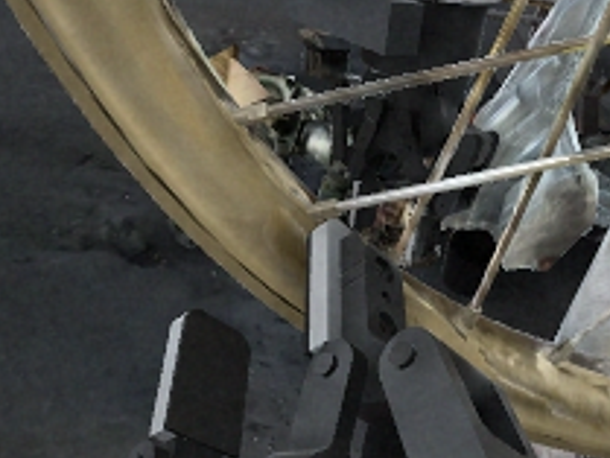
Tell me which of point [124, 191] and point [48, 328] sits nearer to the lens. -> point [48, 328]
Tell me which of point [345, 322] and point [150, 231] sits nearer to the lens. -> point [345, 322]
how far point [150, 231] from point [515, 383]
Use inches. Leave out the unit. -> 18.6
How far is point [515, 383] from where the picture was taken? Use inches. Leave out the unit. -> 7.6
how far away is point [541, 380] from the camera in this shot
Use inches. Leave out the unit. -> 7.6
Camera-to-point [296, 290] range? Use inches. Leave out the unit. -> 7.0
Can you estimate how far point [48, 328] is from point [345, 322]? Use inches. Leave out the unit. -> 16.6
